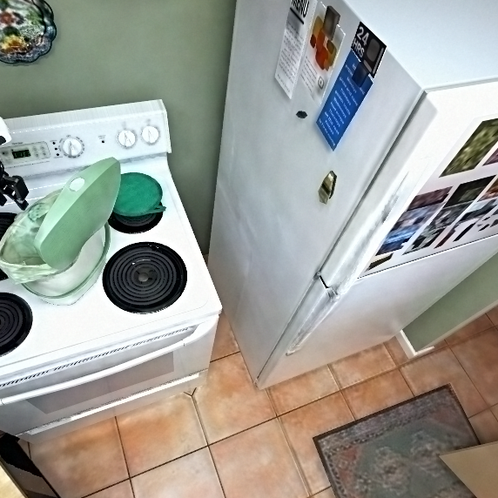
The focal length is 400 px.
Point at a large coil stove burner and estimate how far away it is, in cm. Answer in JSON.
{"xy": [143, 292], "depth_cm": 116.7}
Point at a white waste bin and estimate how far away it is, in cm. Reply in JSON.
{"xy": [65, 249], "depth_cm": 84.6}
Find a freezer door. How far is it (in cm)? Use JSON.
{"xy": [455, 179], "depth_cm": 77.1}
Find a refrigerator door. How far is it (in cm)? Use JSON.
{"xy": [373, 311], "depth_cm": 142.9}
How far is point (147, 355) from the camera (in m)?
1.15
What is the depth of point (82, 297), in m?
1.15
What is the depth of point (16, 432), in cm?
144.3
